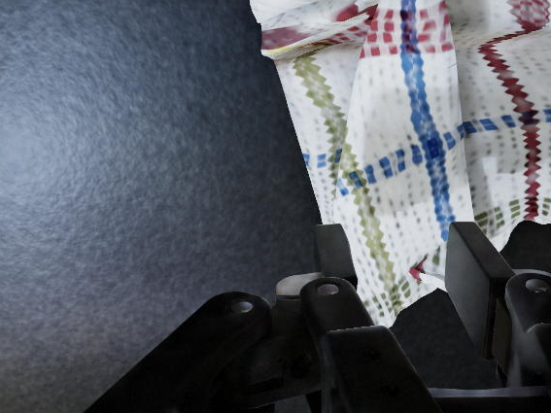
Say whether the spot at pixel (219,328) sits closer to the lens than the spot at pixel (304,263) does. Yep.
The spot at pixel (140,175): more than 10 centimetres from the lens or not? Yep.
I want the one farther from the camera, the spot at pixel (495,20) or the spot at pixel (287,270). The spot at pixel (287,270).
